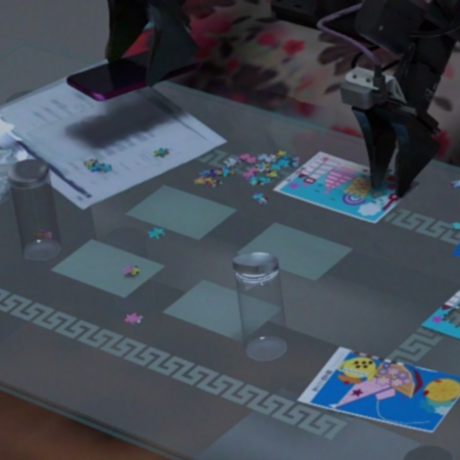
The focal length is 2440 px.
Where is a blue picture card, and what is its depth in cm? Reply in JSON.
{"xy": [373, 395], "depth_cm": 276.0}
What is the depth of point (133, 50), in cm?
362.1
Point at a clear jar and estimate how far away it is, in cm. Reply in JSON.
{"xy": [257, 294], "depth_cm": 278.1}
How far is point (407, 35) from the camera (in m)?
3.003
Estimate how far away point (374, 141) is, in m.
3.049
